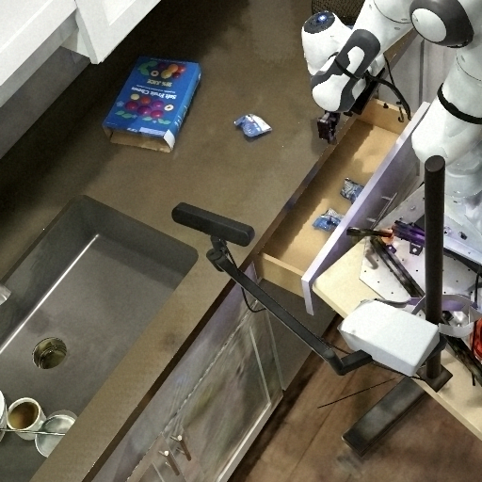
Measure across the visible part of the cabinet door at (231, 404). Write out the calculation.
Actual size: about 41.4 cm
Endpoints: (182, 473), (272, 348)
Size in pixels = sqrt((272 - 182)^2 + (473 - 348)^2) = 154 px
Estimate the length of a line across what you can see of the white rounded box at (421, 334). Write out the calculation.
Actual size: about 24.2 cm
Endpoints: (344, 339), (471, 332)
Size in pixels = sqrt((471 - 344)^2 + (339 - 332)^2) = 127 px
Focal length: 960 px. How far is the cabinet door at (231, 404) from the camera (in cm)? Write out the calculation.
Distance from the camera = focal length * actual size / size in pixels = 960 * 41.4 / 154 = 258.1 cm
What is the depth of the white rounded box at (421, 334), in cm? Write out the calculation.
Distance from the camera = focal length * actual size / size in pixels = 960 * 24.2 / 127 = 182.9 cm
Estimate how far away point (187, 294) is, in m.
2.15
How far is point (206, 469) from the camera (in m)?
2.56
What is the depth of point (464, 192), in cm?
201.0
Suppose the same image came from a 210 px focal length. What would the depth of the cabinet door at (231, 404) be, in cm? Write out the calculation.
Distance from the camera = focal length * actual size / size in pixels = 210 * 41.4 / 154 = 56.5 cm
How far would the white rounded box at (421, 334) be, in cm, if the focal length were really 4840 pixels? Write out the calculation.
Distance from the camera = focal length * actual size / size in pixels = 4840 * 24.2 / 127 = 922.3 cm
